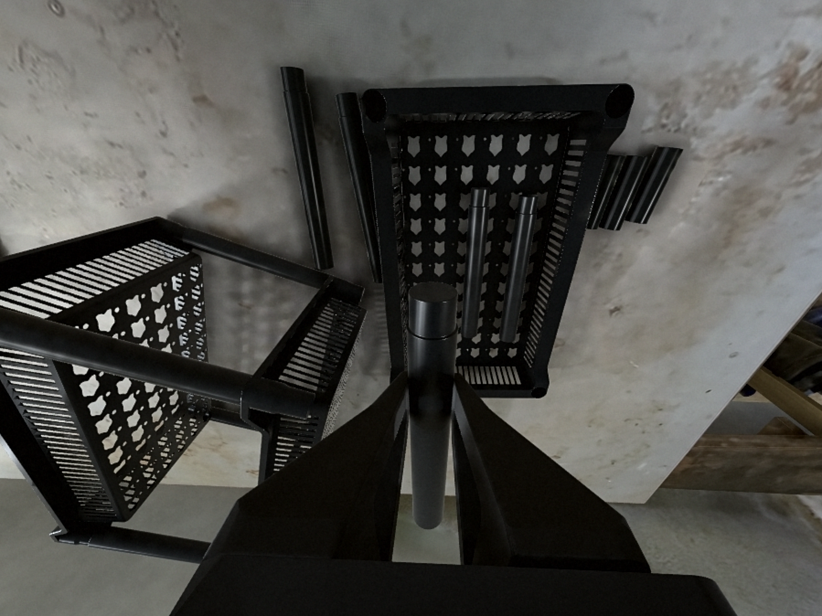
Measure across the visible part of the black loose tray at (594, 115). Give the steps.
Physical size ≈ 25.6 cm
Opposite edges: (497, 86), (503, 398)
Apparent size = √((503 - 497)² + (398 - 86)²) = 312 px
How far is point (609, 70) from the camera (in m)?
0.203
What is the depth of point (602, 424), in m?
0.403
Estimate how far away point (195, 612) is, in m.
0.035
